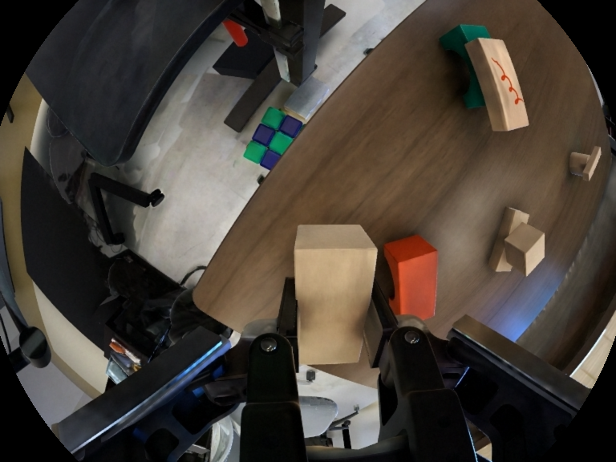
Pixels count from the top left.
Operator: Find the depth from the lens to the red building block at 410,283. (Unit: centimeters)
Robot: 13.5
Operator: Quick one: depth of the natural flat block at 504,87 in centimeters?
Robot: 7.7
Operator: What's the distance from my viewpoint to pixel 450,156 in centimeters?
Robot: 13.6
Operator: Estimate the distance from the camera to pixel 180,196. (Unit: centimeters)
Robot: 83.3
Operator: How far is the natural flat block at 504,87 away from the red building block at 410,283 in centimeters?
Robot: 14.3
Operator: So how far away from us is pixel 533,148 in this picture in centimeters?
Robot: 13.0
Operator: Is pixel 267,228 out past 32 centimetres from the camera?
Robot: No
